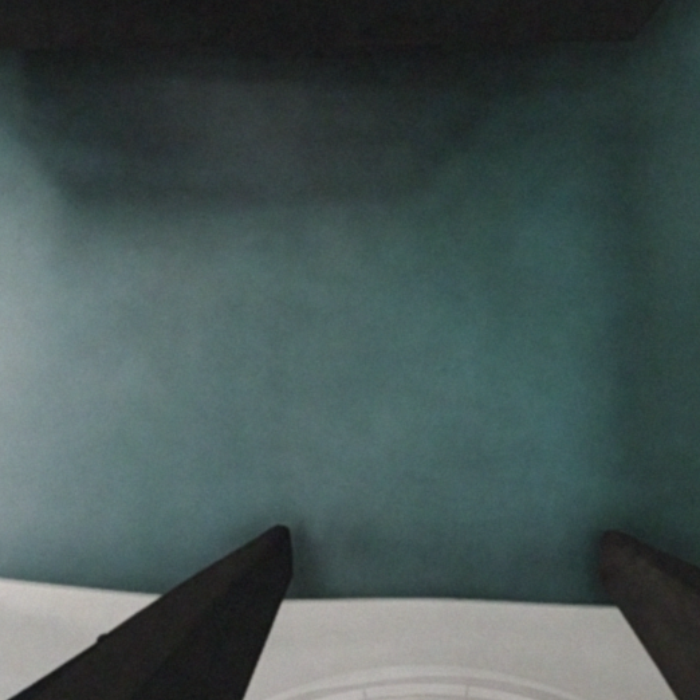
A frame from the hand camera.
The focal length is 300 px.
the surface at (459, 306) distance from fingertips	2.3 in
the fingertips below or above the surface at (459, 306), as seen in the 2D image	below
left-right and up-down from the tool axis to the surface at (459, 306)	0.2 in right; 2.3 in up
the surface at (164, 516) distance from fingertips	2.6 in
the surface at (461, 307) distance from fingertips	2.3 in
